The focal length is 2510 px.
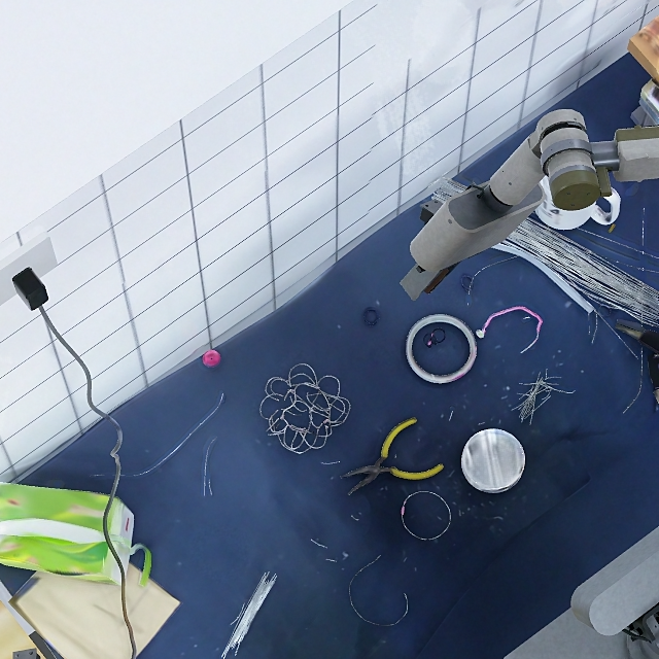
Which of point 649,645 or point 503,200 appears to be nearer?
point 649,645

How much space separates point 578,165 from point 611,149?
0.158 feet

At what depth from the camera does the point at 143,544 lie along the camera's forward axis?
3.135 m

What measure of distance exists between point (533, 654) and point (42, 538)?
0.834 m

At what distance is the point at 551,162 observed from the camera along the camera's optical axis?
2.626 m

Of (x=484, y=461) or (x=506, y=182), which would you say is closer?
(x=506, y=182)

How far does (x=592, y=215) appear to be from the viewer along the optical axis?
10.684ft

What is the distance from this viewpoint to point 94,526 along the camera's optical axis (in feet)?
10.090

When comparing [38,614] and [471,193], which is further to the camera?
[38,614]

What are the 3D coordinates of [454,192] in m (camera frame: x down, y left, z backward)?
(-0.180, -0.164, -3.290)

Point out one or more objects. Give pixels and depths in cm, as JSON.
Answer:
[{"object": "dark cable", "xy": [135, 650], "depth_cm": 306.9}, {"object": "shiny round lid", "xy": [489, 463], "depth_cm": 314.3}, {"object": "white strip", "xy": [575, 296], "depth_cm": 324.2}, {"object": "yellow handled pliers", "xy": [378, 470], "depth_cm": 316.4}, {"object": "white ring", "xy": [418, 325], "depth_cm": 322.1}]

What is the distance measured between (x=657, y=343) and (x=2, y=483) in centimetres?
84.9

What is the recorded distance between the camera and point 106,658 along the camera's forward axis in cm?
309.2

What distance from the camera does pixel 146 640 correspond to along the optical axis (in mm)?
3099

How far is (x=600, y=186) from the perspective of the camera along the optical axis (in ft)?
8.588

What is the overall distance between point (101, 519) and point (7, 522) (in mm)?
114

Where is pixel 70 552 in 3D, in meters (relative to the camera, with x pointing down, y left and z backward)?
(0.273, 0.317, -3.069)

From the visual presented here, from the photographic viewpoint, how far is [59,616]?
10.198 ft
